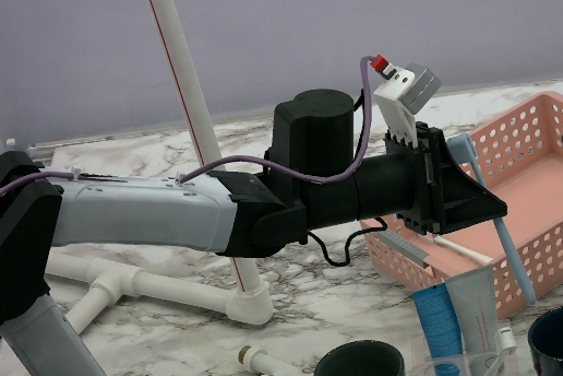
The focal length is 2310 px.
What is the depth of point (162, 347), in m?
2.52
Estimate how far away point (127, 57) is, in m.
2.87
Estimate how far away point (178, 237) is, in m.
2.07
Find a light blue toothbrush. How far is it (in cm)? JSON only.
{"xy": [529, 291], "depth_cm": 224.6}
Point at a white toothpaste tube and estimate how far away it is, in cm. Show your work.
Location: (476, 336)
Edges: (457, 316), (496, 304)
Span in pixels = √((496 − 457)² + (316 − 304)²) = 41 px
Physical span ≈ 4.1 cm
Depth = focal length × physical span / span in pixels = 2310 × 4.1 / 41 = 231.0 cm
